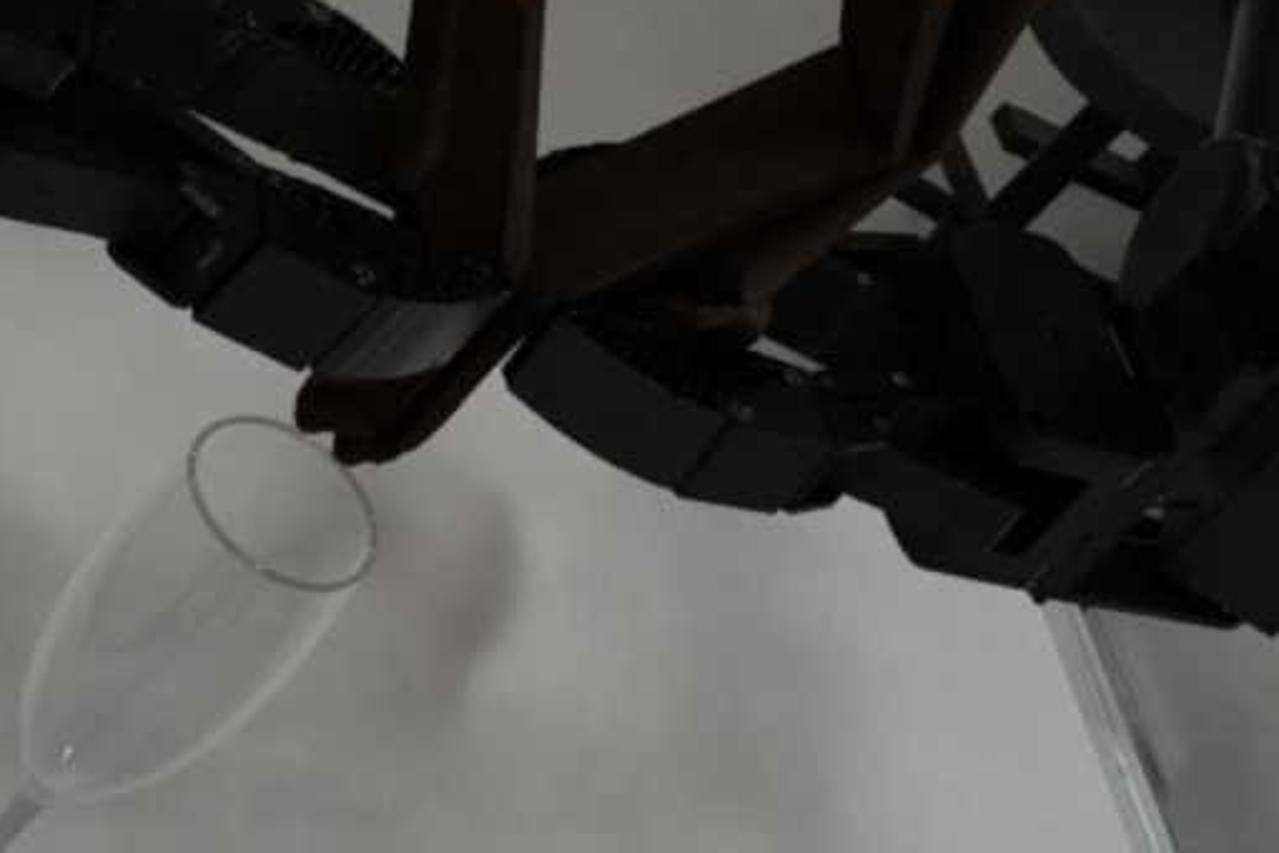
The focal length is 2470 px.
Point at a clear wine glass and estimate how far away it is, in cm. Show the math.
Pixel: (94, 703)
Endpoints: (45, 623), (197, 757)
Span in the image = sqrt((197 - 45)^2 + (757 - 623)^2) = 203 px
Actual span: about 5.3 cm
Distance from the camera = focal length * actual span / span in the image = 2470 * 5.3 / 203 = 64.5 cm
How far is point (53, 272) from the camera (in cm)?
96.2
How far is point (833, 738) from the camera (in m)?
1.060
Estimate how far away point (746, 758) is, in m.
1.016
